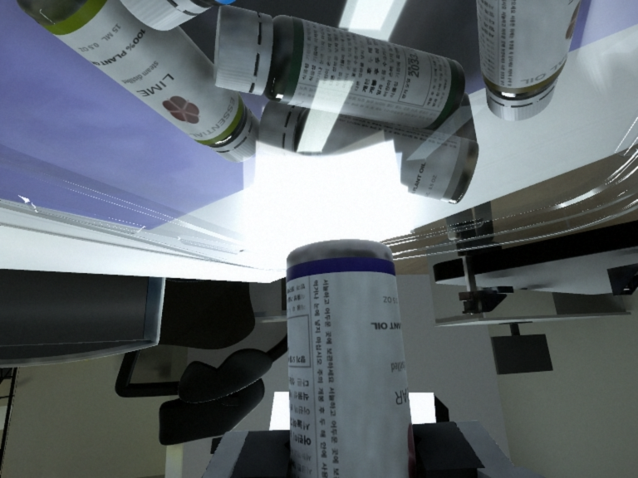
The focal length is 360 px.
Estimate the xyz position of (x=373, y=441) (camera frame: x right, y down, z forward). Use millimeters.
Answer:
(9, 34, 61)

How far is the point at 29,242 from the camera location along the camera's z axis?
323 mm

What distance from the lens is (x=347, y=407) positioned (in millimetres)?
62

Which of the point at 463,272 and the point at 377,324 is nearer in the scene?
the point at 377,324

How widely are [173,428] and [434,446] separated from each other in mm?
1600

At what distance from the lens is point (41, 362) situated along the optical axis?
63.0cm

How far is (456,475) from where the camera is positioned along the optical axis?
60 millimetres

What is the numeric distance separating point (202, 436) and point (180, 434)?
0.268 feet

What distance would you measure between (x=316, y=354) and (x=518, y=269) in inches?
17.70

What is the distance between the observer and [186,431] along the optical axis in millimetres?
1401

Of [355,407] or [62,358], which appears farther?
[62,358]

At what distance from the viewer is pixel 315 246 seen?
0.07 metres

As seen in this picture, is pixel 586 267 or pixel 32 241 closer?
pixel 32 241

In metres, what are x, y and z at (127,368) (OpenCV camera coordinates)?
(-0.726, 0.493, 1.383)

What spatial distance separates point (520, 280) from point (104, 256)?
57.5 cm

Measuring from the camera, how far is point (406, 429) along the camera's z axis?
0.214 ft

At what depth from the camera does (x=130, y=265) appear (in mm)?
426
